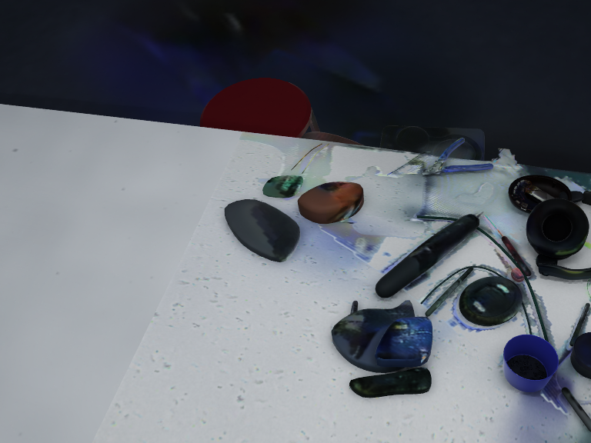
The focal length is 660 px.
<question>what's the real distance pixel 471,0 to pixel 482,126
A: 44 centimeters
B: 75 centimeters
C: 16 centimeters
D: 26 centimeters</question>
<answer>B</answer>
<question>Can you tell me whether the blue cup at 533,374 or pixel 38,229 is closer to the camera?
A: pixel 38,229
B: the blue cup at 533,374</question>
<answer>B</answer>
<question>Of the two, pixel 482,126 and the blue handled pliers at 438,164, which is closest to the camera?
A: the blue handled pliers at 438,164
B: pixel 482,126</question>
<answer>A</answer>
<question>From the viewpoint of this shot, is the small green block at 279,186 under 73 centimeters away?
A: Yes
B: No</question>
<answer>B</answer>
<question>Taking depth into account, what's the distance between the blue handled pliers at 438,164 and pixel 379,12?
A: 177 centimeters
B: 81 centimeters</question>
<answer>A</answer>
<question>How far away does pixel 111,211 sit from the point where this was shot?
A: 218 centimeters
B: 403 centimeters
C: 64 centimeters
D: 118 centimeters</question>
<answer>D</answer>
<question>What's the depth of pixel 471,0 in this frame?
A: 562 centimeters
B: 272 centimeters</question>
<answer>B</answer>
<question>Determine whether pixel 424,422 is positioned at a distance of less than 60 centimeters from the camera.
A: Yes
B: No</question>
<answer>B</answer>
